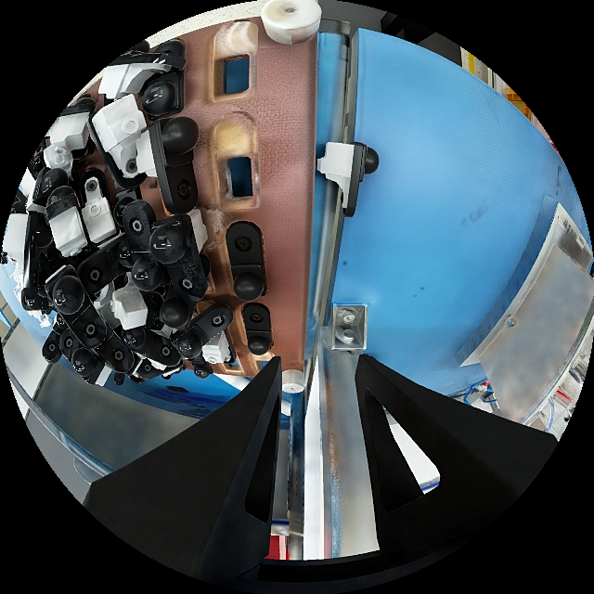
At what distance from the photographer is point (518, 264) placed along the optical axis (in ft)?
0.51

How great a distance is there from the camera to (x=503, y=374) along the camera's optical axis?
7.46 inches

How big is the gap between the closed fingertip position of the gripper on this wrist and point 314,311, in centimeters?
13.3

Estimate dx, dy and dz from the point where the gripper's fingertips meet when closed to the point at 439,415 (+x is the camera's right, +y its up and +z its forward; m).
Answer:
(0.020, 0.005, -0.052)

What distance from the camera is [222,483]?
0.060ft

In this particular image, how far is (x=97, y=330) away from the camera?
84 mm

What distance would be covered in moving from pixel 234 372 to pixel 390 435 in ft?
0.68

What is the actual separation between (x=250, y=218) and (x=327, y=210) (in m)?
0.07

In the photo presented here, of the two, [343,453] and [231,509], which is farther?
[343,453]

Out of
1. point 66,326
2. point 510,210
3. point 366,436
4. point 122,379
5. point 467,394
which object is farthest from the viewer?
point 467,394

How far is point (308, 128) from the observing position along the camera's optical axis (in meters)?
0.08

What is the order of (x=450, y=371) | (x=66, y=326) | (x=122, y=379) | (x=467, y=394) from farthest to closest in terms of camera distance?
(x=467, y=394) → (x=450, y=371) → (x=122, y=379) → (x=66, y=326)

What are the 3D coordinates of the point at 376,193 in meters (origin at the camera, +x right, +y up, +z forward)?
(0.059, 0.077, 0.133)

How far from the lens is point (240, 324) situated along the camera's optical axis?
0.17m

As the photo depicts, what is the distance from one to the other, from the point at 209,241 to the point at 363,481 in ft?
0.66

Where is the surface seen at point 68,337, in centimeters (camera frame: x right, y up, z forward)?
(-17.8, -3.1, 8.6)

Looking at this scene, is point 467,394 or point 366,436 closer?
point 366,436

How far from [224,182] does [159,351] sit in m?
0.13

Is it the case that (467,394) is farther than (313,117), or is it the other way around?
(467,394)

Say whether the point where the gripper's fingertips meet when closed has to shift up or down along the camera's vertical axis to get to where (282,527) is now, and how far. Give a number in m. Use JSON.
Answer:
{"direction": "down", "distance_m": 0.267}

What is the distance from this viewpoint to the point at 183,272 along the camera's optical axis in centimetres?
10.3

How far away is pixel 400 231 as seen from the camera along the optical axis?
152 millimetres

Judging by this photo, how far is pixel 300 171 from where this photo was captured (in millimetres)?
91

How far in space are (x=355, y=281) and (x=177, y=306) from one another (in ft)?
0.49

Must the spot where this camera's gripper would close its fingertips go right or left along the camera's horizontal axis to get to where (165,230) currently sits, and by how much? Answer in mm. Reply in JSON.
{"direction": "left", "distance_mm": 70}

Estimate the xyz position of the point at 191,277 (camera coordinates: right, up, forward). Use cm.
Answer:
(-5.9, 1.1, 10.5)

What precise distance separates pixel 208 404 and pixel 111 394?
0.61 m
